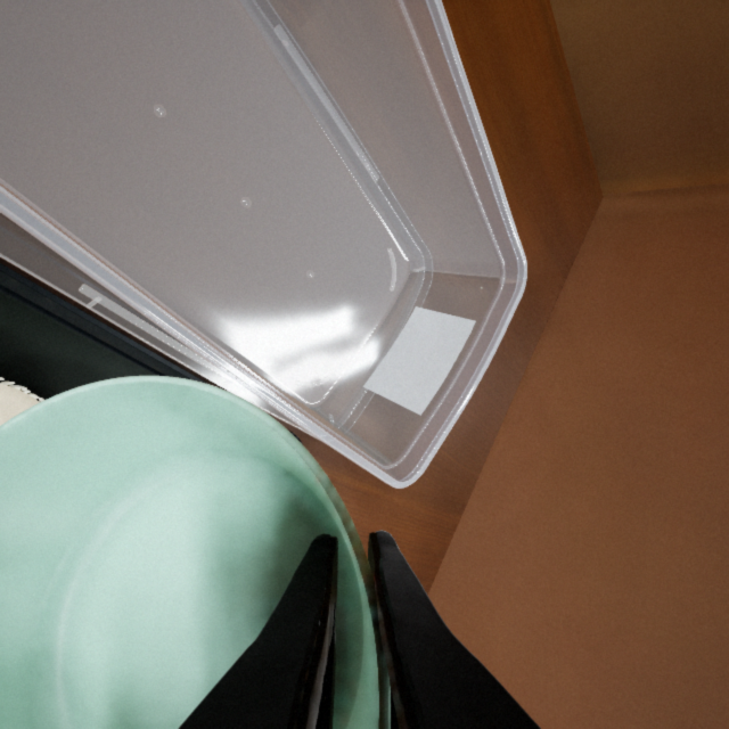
Measured from the camera, is pixel (586, 549) farther than pixel (34, 603)?
Answer: yes
Pixel (558, 67) and pixel (718, 582): which of them is farther from the lens?
Answer: pixel (558, 67)
closer one? pixel (150, 587) / pixel (527, 564)
Answer: pixel (150, 587)
Is the camera more than 220 mm away from pixel (445, 472)?
Answer: yes
